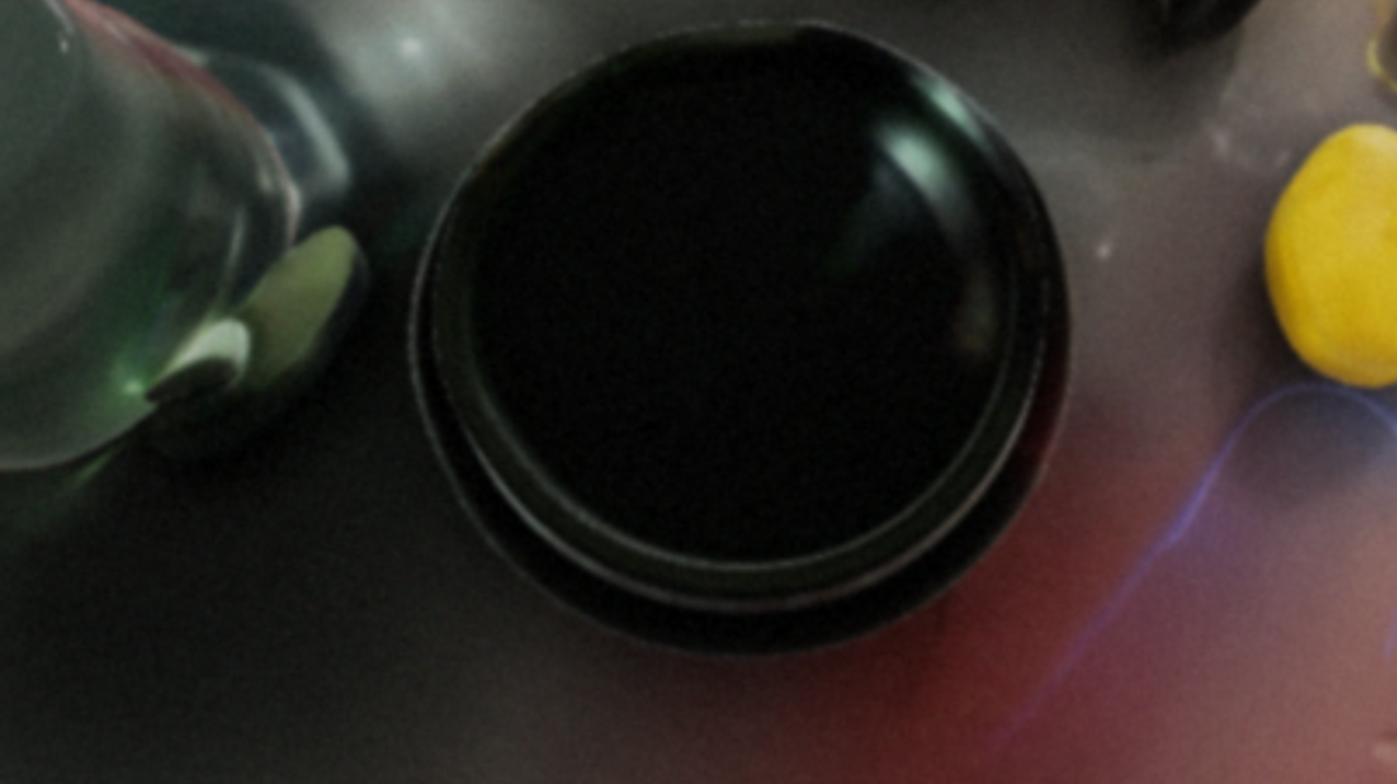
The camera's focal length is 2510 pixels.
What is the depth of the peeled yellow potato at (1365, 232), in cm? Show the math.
Physical span ≈ 7.8 cm
Edges: (1365, 125), (1365, 384)
Apparent span = 384 - 125 = 259 px
Distance from the camera = focal length · physical span / apparent span = 2510 · 7.8 / 259 = 75.6 cm
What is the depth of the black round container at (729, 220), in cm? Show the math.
Physical span ≈ 17.0 cm
Edges: (516, 570), (978, 108)
Apparent span = √((978 - 516)² + (570 - 108)²) = 653 px
Distance from the camera = focal length · physical span / apparent span = 2510 · 17.0 / 653 = 65.3 cm
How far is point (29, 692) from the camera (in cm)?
69.6
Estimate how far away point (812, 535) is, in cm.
63.5
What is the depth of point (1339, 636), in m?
0.710
